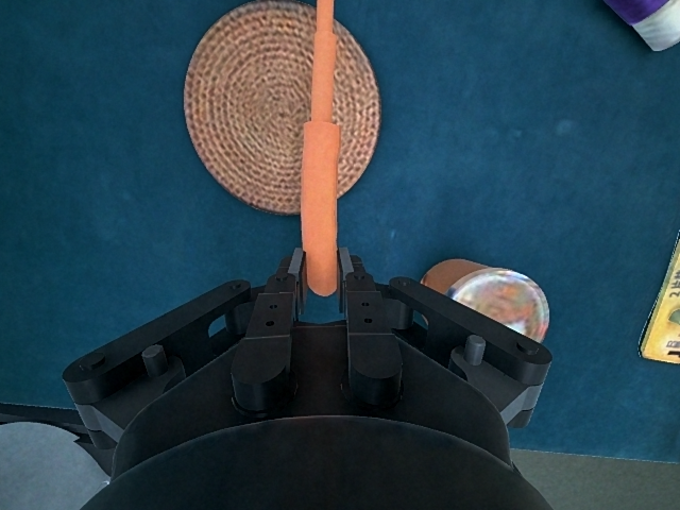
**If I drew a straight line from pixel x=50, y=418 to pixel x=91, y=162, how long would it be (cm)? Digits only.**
27.3

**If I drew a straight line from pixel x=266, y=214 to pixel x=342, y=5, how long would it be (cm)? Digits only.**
17.9

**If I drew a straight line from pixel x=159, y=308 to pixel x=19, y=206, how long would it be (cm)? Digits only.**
14.2

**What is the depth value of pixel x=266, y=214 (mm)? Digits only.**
251

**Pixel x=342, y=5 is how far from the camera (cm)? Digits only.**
21.9

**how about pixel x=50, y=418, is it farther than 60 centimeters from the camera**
No

